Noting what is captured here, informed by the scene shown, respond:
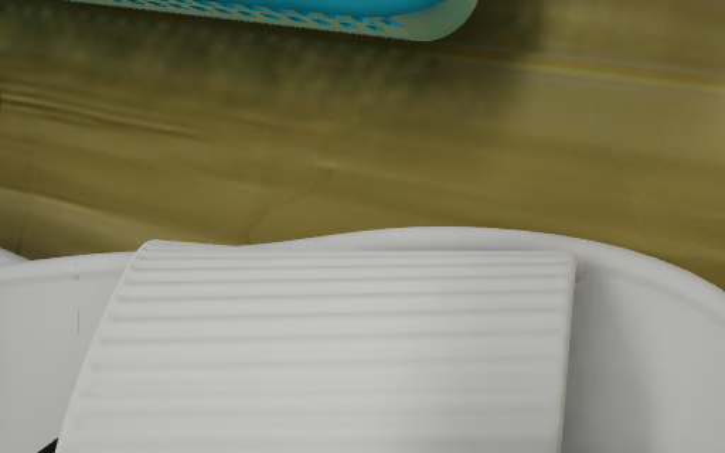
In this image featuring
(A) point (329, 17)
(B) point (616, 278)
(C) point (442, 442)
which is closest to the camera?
(C) point (442, 442)

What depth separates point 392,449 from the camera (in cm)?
9.0

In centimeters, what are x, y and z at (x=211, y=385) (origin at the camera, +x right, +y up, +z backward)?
(-2.0, -2.1, -9.3)

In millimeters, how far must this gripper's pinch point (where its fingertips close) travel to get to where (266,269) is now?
31

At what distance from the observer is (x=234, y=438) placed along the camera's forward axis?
0.294ft

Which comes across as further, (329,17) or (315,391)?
(329,17)

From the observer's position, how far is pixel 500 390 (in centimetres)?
9.1

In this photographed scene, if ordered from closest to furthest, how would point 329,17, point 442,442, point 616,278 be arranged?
point 442,442 < point 616,278 < point 329,17

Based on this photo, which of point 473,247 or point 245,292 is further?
point 473,247

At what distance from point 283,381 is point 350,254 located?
0.029 metres

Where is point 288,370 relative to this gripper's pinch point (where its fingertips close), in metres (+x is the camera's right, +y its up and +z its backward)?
(-0.002, 0.017, 0.013)

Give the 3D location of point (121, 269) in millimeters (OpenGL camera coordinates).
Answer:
(-51, -9, -150)

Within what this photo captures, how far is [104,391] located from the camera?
0.093m

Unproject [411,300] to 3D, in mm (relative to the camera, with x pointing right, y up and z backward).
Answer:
(7, -11, -101)

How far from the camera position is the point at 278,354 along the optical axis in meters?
0.095

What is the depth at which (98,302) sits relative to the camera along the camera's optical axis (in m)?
0.152

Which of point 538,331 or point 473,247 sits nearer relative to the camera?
point 538,331

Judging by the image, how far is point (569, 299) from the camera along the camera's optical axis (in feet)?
0.330

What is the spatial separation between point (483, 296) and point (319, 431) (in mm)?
30

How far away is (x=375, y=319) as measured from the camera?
0.098 metres

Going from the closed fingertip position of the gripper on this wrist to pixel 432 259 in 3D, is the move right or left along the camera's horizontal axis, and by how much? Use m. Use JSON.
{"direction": "right", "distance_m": 0.019}

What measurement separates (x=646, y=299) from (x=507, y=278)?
1.18 inches

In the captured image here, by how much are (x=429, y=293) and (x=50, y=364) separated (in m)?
0.098

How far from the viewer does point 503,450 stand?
0.090 meters

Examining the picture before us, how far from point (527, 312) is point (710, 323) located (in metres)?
0.038
